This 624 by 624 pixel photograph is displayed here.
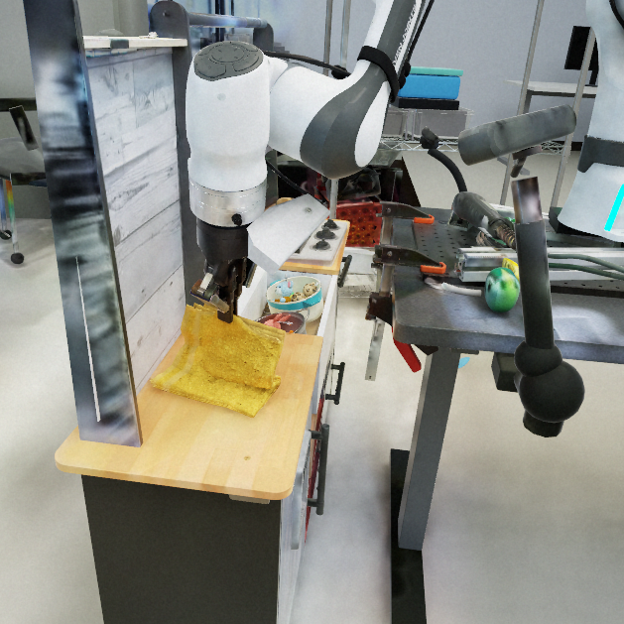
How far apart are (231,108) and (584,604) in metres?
1.244

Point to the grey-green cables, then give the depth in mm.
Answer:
[585,257], 752 mm

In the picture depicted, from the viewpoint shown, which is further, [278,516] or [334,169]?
[278,516]

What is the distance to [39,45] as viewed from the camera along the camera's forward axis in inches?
21.66

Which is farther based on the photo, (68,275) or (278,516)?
(278,516)

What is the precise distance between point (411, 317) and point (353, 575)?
75.4 cm

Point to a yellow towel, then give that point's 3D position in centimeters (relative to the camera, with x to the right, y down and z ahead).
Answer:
[201,375], at (-16.4, 9.5, 87.4)

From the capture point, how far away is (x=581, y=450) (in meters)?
1.710

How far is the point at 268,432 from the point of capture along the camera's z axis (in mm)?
786

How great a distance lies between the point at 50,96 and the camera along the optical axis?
0.569 meters

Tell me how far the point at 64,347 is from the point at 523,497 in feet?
5.164

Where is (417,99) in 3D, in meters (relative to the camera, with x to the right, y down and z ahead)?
(0.383, -0.773, 2.132)

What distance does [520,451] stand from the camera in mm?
1690

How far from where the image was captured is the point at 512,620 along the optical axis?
47.12 inches

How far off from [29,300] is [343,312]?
1.301 m

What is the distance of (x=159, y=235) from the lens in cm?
88.9

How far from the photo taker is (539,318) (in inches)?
22.82

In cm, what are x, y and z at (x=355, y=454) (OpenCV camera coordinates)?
(12.2, 40.0, 163.9)

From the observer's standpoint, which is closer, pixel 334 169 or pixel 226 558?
pixel 334 169

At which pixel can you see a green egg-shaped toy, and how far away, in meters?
(503, 285), 0.777 meters
